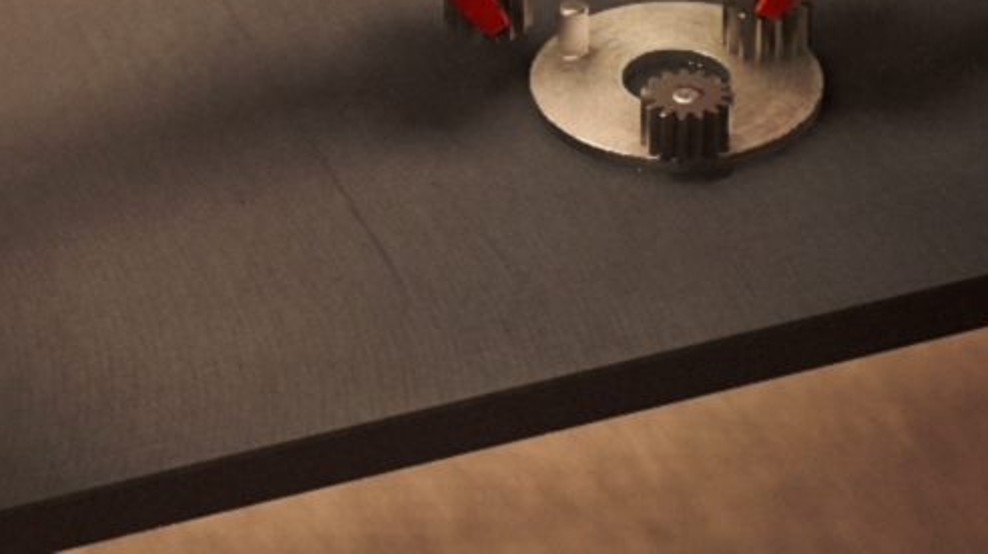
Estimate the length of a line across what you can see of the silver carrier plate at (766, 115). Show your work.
Actual size: about 13.7 cm
Opposite edges: (530, 84), (823, 89)
Size in pixels = sqrt((823 - 530)^2 + (89 - 84)^2) = 293 px
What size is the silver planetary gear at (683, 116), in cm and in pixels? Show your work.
Actual size: about 4.2 cm
Opposite edges: (640, 116), (732, 116)
Size in pixels = 732 - 640 = 92 px
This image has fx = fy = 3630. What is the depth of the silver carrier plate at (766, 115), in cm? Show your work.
Depth = focal length * actual size / size in pixels = 3630 * 13.7 / 293 = 169.7 cm
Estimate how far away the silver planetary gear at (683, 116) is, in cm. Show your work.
Depth = focal length * actual size / size in pixels = 3630 * 4.2 / 92 = 165.7 cm
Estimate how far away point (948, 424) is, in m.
2.929
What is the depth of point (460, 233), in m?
1.621
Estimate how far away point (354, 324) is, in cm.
156.6
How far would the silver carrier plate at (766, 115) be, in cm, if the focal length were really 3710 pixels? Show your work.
Depth = focal length * actual size / size in pixels = 3710 * 13.7 / 293 = 173.5 cm
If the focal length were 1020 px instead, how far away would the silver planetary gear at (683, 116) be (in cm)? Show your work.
Depth = focal length * actual size / size in pixels = 1020 * 4.2 / 92 = 46.6 cm
